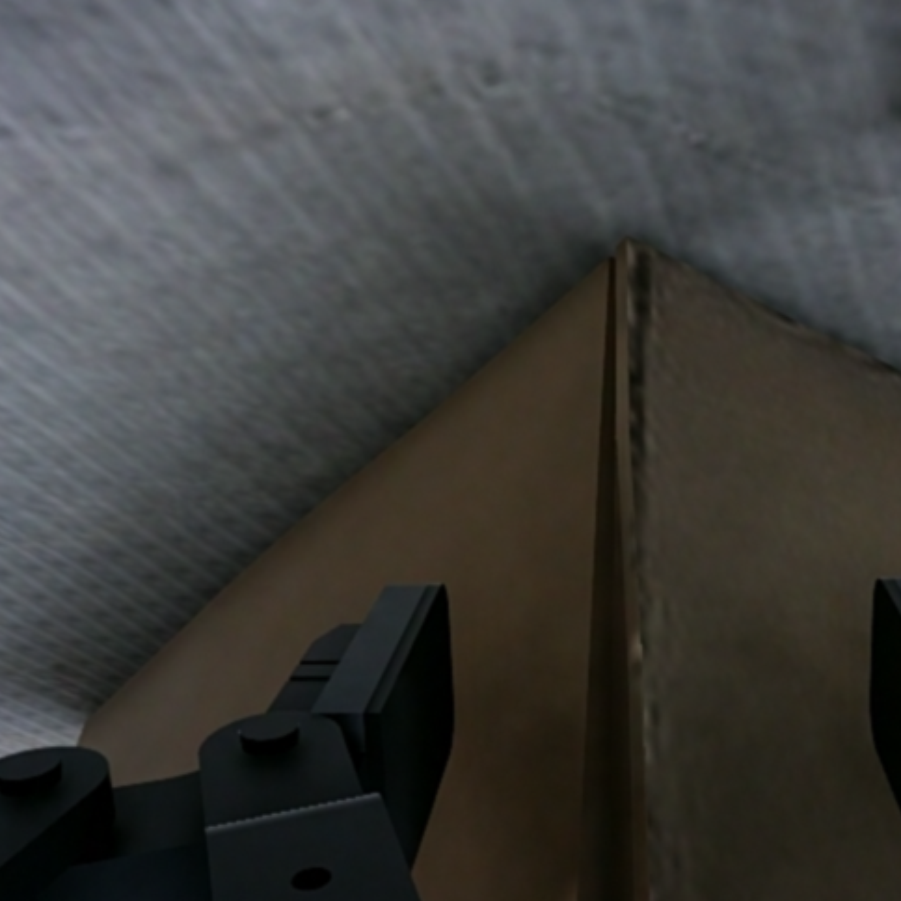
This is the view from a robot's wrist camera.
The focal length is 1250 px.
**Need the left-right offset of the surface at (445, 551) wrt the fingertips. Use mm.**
left: 32 mm

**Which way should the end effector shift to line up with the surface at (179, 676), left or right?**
left

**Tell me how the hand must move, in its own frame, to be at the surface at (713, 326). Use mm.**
right: 8 mm, up: 35 mm and forward: 39 mm

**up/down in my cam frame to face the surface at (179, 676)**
down

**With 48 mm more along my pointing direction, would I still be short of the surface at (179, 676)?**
yep

